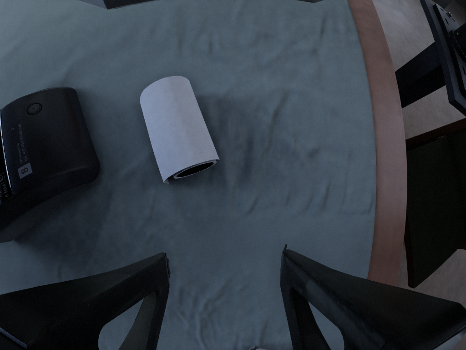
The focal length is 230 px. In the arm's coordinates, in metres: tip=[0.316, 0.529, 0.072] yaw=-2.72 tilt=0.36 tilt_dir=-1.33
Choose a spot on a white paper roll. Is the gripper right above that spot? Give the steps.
White paper roll: at (174, 151)
Going straight down, the gripper lands at: (222, 242)
Gap right in the image ≈ -0.026 m
Gap up in the image ≈ 0.053 m
Image right, in the arm's axes = (cos(yaw), sin(yaw)) = (cos(-2.72), sin(-2.72)) = (-0.912, -0.409)
Image up, in the arm's axes = (-sin(yaw), cos(yaw)) = (0.409, -0.912)
Move = gap right × image right + gap up × image up = -0.026 × (-0.912, -0.409) + 0.053 × (0.409, -0.912) = (0.045, -0.038) m
New position = tip + move = (0.316, 0.529) + (0.045, -0.038) = (0.361, 0.491) m
Length of the move = √(0.045² + (-0.038)²) = 0.059 m
Lined up (within 0.02 m)? 0.059 ≥ 0.02, so no
